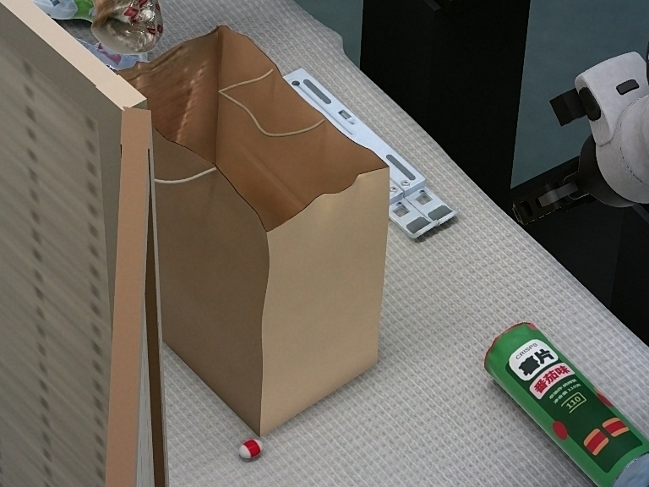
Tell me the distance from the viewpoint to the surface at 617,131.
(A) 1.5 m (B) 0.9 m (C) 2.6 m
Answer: C
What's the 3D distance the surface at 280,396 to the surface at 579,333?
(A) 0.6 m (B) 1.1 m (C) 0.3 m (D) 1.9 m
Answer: C
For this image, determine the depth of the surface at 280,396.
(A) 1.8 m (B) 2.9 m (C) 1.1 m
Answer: B
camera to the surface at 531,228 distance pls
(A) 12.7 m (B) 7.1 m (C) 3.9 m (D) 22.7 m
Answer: C
